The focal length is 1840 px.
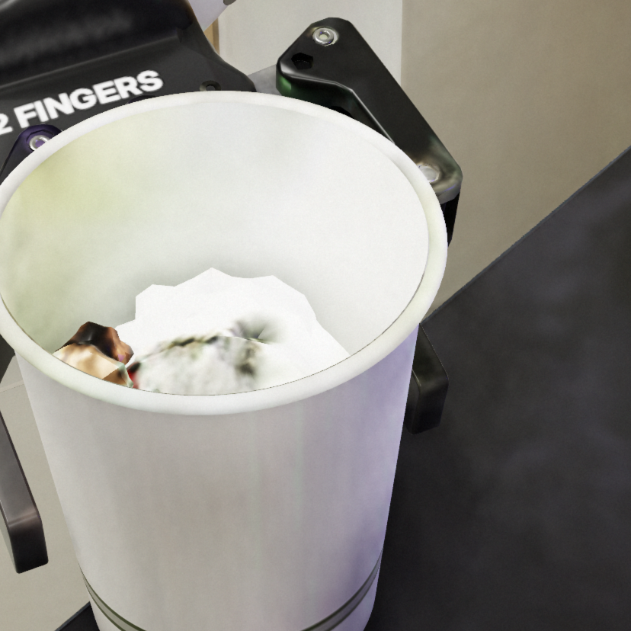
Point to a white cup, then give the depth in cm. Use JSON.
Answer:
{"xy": [178, 517], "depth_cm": 34.4}

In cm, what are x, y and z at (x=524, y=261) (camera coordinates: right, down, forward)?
(5.6, -1.5, 49.5)

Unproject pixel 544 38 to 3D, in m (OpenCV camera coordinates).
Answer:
(0.154, -0.186, 1.236)

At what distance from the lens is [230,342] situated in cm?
36.3

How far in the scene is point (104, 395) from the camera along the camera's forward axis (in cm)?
31.6

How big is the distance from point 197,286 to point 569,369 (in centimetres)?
12.4

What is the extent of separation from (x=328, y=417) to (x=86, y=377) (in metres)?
0.044

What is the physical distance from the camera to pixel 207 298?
37.6 cm

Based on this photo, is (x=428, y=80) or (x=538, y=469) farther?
(x=428, y=80)

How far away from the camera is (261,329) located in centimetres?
37.0

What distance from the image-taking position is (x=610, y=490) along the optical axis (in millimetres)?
438

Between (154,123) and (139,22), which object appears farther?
(139,22)

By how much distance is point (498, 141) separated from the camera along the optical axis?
50.37 inches

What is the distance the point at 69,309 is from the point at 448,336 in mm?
125

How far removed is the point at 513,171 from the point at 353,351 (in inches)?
36.31

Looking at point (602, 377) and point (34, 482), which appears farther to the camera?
point (34, 482)

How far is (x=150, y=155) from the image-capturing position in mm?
379

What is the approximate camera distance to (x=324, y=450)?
33.7cm
